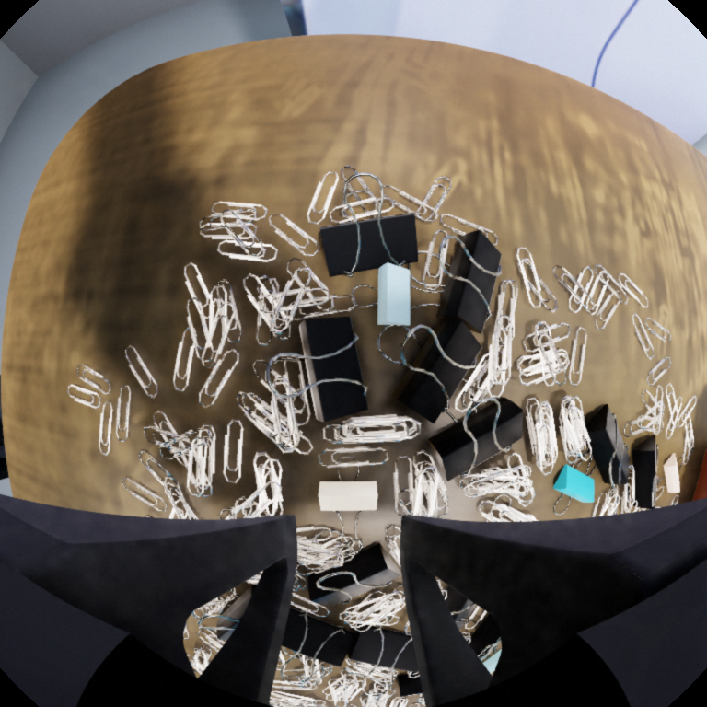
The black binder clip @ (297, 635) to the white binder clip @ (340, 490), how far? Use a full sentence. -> Measured in 3D, the distance from the black binder clip @ (297, 635) to the white binder clip @ (340, 490) is 7.2 centimeters.
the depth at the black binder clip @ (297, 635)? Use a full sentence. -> From the look of it, the black binder clip @ (297, 635) is 9.7 centimeters from the camera.
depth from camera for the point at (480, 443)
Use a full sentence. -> The point at (480, 443) appears at a camera distance of 9.9 centimeters.
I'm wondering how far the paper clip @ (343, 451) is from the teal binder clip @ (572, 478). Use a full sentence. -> The 3D distance between the teal binder clip @ (572, 478) and the paper clip @ (343, 451) comes to 9.3 centimeters.
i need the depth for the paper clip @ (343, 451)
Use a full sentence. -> The range from the camera to the paper clip @ (343, 451) is 10.9 centimeters.
